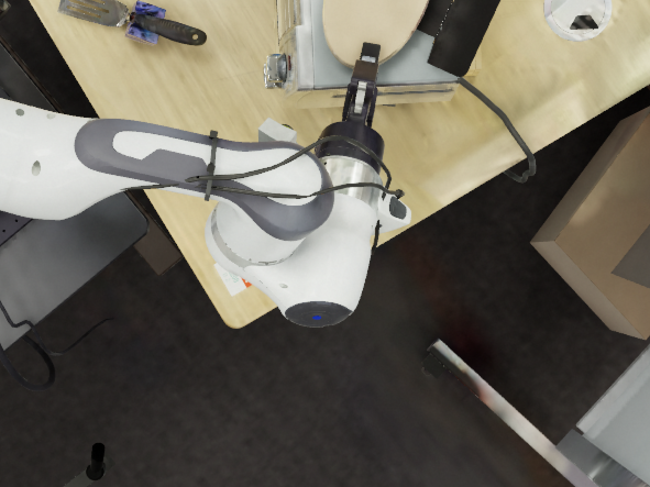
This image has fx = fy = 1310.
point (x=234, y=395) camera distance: 9.1 feet
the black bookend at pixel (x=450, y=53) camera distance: 5.2 feet
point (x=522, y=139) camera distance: 6.0 feet
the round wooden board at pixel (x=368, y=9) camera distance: 5.1 feet
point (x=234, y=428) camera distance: 9.1 feet
